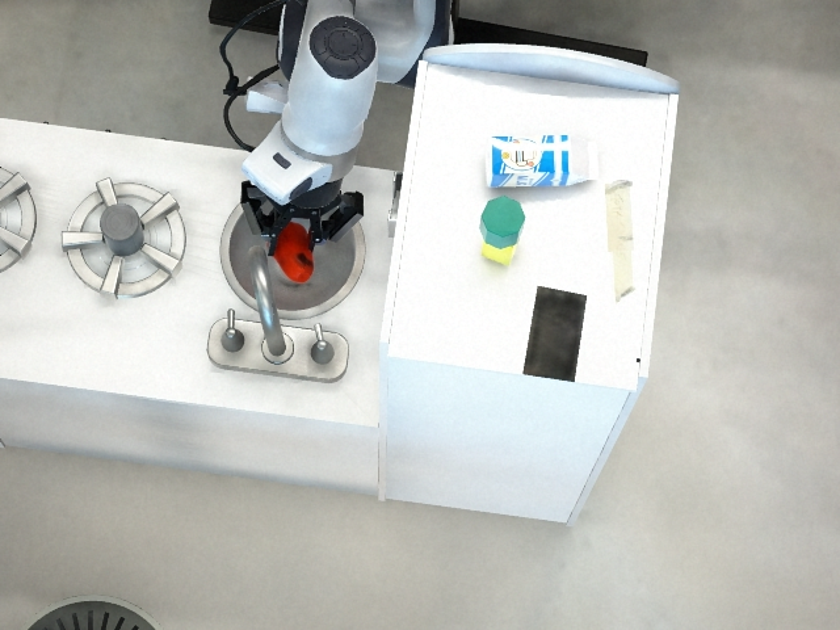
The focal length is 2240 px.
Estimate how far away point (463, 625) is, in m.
2.872
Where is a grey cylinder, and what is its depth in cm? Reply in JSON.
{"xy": [122, 223], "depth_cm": 246.6}
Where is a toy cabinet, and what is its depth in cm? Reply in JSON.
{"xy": [595, 64], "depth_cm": 214.5}
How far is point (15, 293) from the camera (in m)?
2.512
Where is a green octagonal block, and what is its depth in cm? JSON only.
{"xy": [505, 215], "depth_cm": 204.7}
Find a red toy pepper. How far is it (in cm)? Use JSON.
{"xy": [295, 257], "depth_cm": 251.1}
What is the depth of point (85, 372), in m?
2.490
